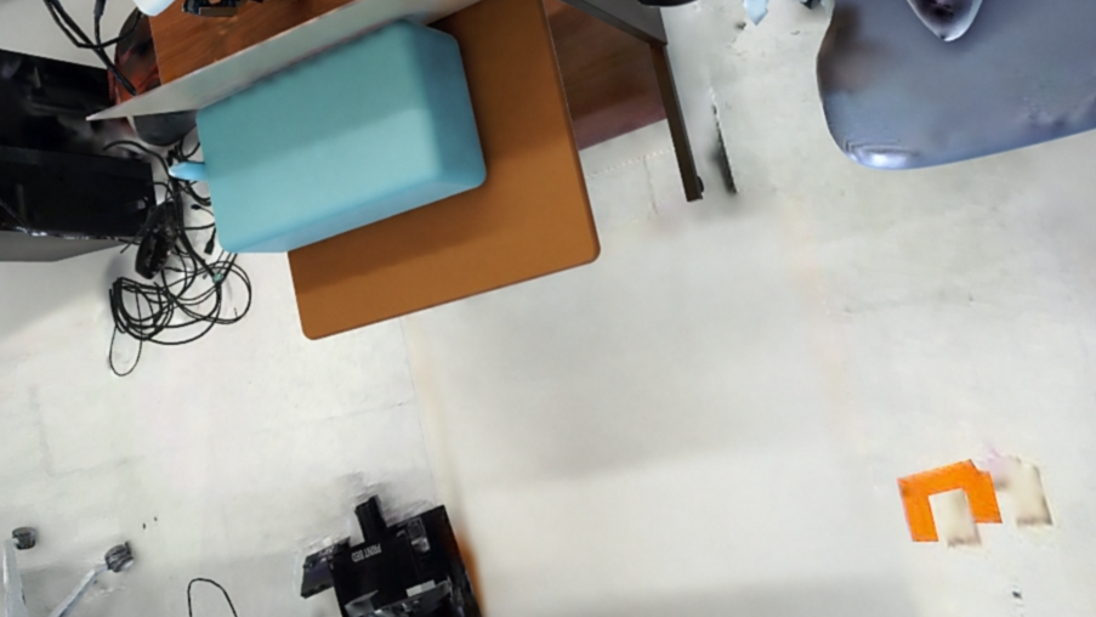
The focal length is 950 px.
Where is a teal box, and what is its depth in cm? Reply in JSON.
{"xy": [382, 143], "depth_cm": 124.5}
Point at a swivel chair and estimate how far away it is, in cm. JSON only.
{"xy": [118, 552], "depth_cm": 253.7}
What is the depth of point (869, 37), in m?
1.192
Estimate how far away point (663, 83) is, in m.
1.791
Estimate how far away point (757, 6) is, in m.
1.213
